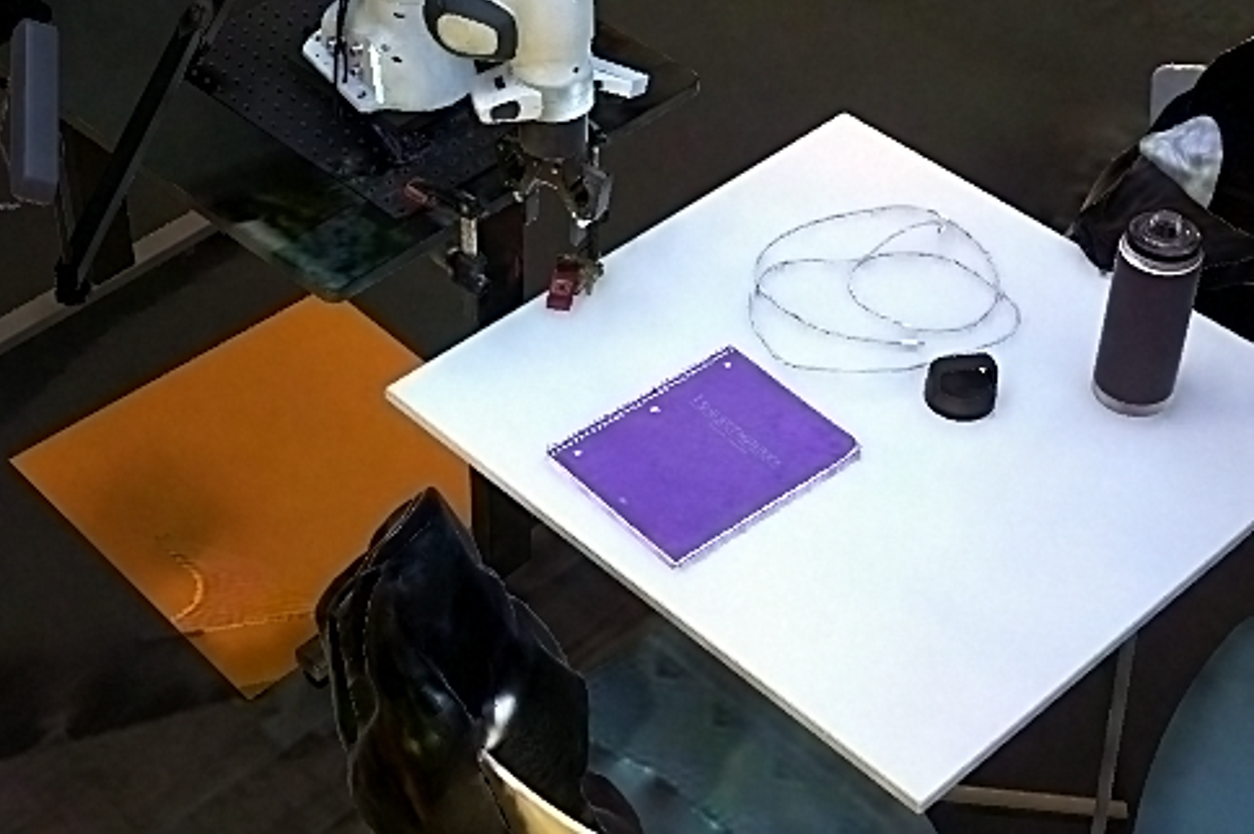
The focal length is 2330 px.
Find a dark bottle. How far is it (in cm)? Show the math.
Pixel: (1128, 358)
Edge pixels: (1104, 322), (1186, 338)
Size in pixels = √((1186 - 1104)² + (338 - 322)²) = 84 px
Physical size ≈ 8.4 cm
Depth = focal length × physical size / size in pixels = 2330 × 8.4 / 84 = 233.0 cm
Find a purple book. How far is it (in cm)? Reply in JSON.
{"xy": [742, 426], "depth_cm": 249.4}
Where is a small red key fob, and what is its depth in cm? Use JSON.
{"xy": [566, 283], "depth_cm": 268.8}
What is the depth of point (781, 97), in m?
4.201
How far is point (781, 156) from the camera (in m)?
2.880
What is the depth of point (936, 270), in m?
2.699
